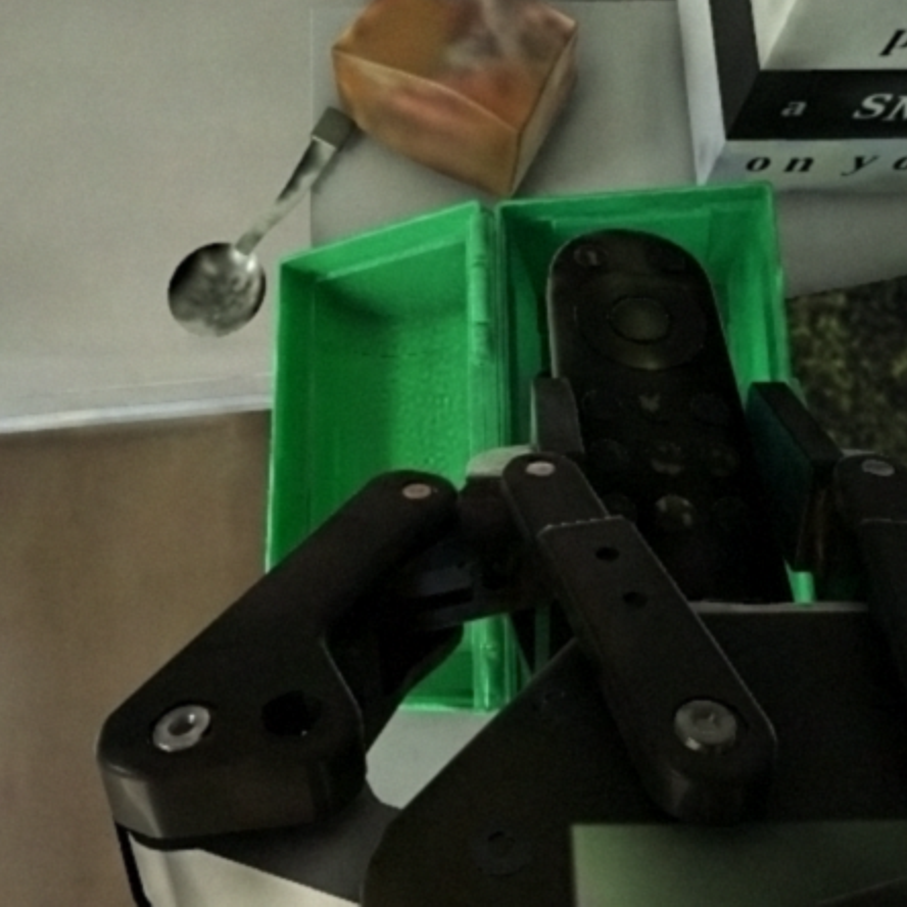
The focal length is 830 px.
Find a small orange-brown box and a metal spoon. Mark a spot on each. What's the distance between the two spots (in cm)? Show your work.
Small orange-brown box: at (460, 29), depth ≈ 28.0 cm
Metal spoon: at (213, 284), depth ≈ 28.5 cm
Difference across the image ≈ 12.1 cm
Depth difference = 28.5 - 28.0 = 0.5 cm
Distance = √(difference across the image² + depth difference²) = √(12.1² + 0.5²) = 12.1 cm
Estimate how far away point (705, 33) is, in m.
0.291
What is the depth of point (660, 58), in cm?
32.3
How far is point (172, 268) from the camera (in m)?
0.575
